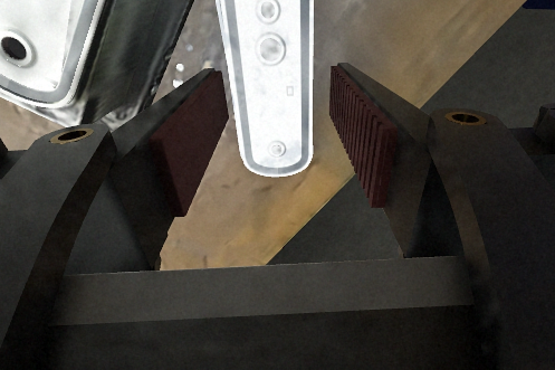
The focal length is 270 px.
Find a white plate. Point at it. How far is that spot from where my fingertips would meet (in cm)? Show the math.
Where the fingertips would meet: at (277, 92), depth ≈ 12.2 cm
White plate: at (259, 101), depth ≈ 13.3 cm
Forward = object depth - fingertip depth = 13.3 - 12.2 = 1.1 cm
Right of the fingertips ≈ -0.9 cm
Down from the fingertips ≈ 0.1 cm
Distance = √(forward² + right² + down²) = √(1.1² + (-0.9)² + 0.1²) = 1.4 cm
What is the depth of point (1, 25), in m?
0.082
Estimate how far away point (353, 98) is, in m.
0.081
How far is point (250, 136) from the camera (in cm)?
14.2
